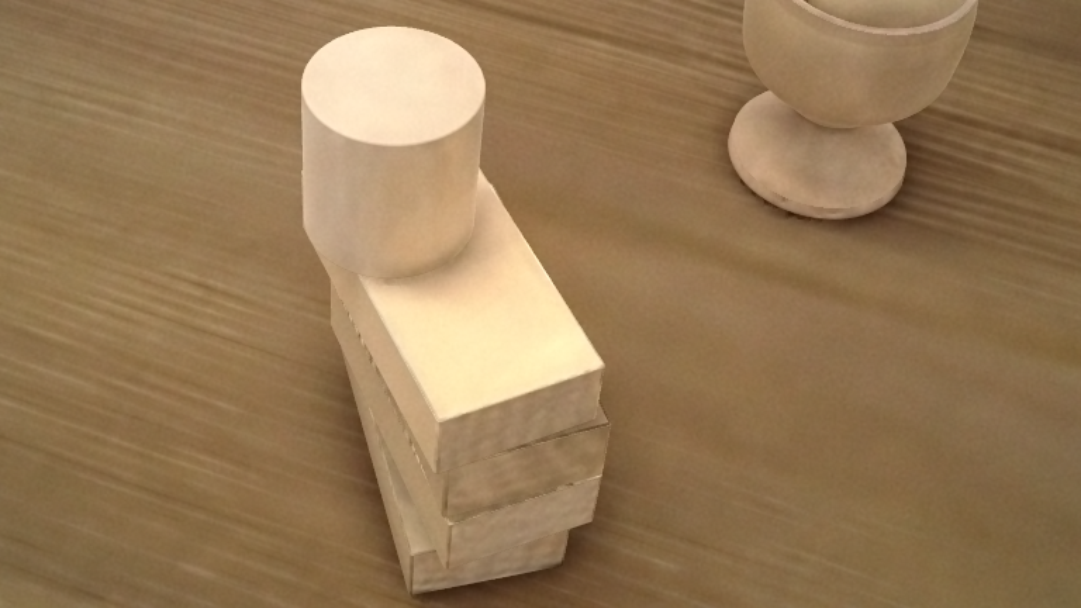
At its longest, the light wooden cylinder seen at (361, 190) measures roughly 41 mm.
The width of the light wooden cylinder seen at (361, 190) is 28 mm.
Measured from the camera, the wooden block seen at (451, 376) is 269 mm away.
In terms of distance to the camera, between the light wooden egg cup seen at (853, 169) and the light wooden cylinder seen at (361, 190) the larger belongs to the light wooden egg cup.
